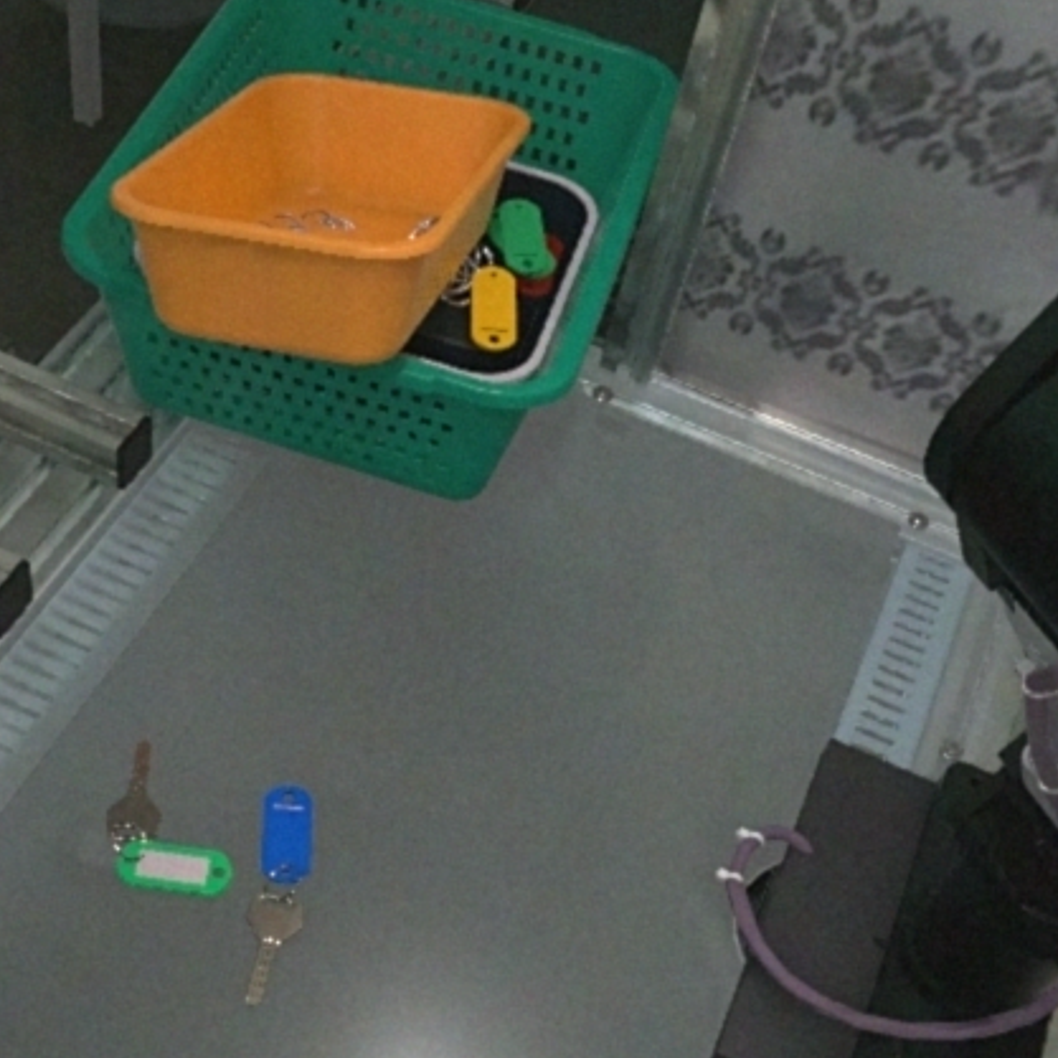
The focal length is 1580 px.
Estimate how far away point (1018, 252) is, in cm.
78.4
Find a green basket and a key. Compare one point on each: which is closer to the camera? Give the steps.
Green basket: pixel (615, 145), depth ≈ 93.5 cm
Key: pixel (143, 856), depth ≈ 68.9 cm
Comparison: 68.9 < 93.5
Answer: key
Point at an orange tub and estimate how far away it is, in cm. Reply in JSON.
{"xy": [351, 163], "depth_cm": 84.3}
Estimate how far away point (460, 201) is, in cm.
68.6
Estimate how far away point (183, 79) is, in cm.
84.2
